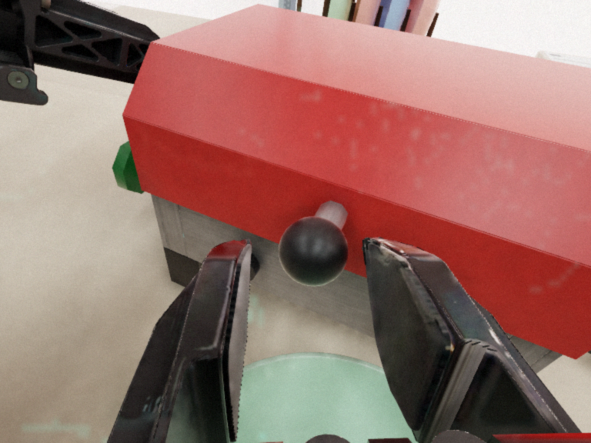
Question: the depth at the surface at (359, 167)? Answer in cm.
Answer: The camera is 11.4 centimeters from the surface at (359, 167).

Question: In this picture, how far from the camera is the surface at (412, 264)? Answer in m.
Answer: The camera is 0.073 meters from the surface at (412, 264).

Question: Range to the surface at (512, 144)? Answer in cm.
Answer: It's 10.6 centimeters away.

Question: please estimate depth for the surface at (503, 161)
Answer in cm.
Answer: Somewhere near 10.6 centimeters.

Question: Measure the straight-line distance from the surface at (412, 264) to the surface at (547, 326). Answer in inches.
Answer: About 3.1 inches.

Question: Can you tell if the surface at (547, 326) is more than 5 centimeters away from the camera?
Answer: yes

